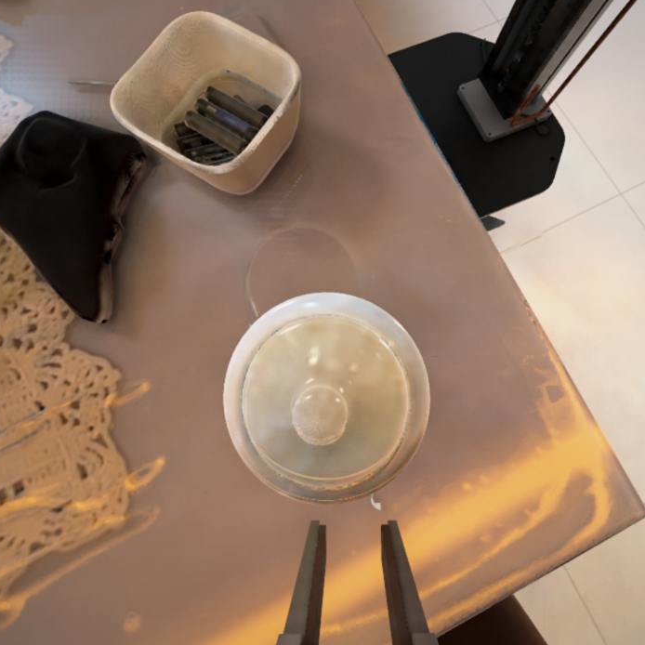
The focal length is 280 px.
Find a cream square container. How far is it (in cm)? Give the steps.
Location: (190, 62)
Edges: (171, 160), (256, 34)
Span in the image = √((256 − 171)² + (160 − 34)²) = 152 px
True span ≈ 8.9 cm
Distance from the camera = focal length × true span / span in the image = 280 × 8.9 / 152 = 16.4 cm
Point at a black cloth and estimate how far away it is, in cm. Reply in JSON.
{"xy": [48, 214], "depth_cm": 16.3}
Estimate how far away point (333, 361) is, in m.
0.074
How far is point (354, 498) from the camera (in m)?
0.084
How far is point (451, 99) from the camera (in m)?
0.748
